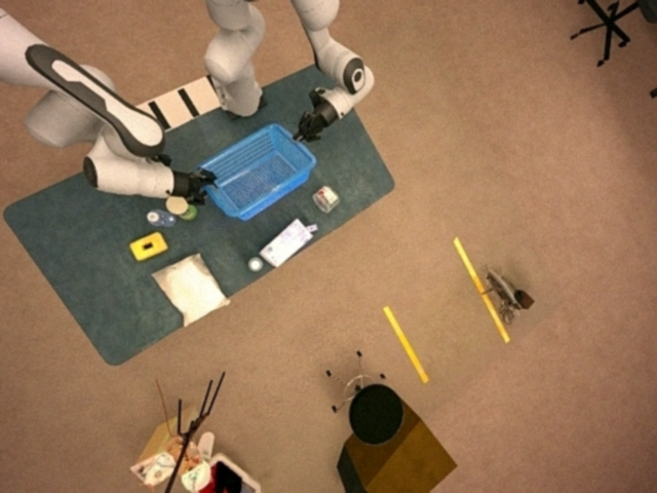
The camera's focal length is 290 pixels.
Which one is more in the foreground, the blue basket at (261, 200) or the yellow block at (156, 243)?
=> blue basket
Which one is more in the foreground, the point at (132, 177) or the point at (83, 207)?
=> point at (132, 177)
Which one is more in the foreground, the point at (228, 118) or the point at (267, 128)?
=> point at (267, 128)
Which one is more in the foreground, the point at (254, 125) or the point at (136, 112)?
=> point at (136, 112)
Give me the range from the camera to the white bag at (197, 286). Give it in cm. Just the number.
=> 113.0
